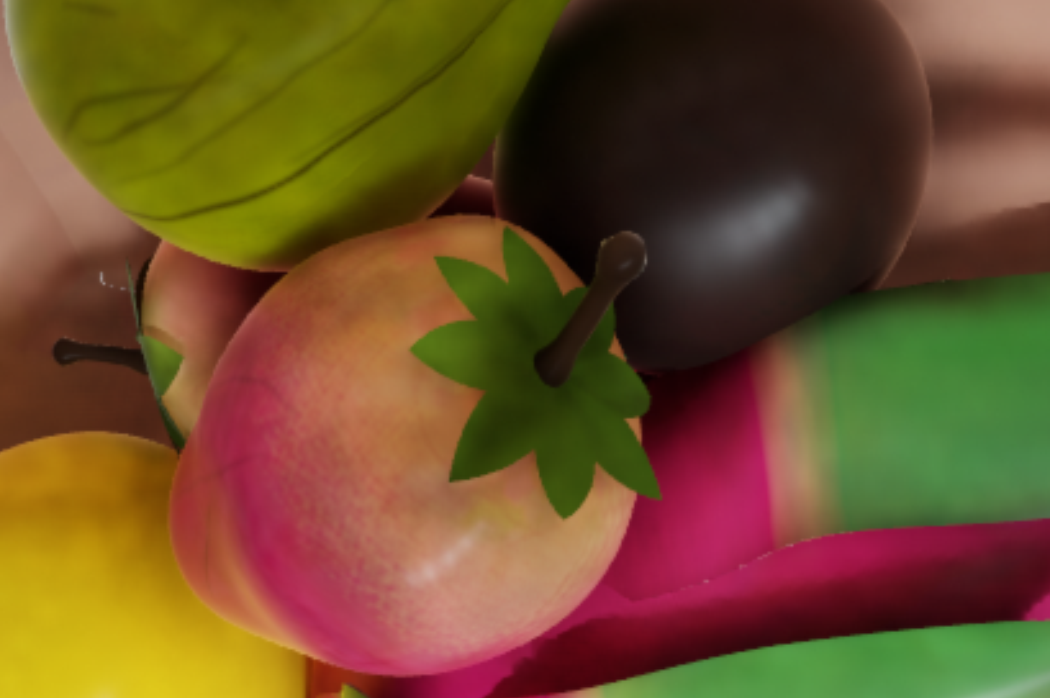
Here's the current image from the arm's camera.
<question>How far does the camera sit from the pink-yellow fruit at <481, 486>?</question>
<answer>5.2 inches</answer>
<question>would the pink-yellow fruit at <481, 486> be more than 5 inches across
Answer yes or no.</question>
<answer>No</answer>
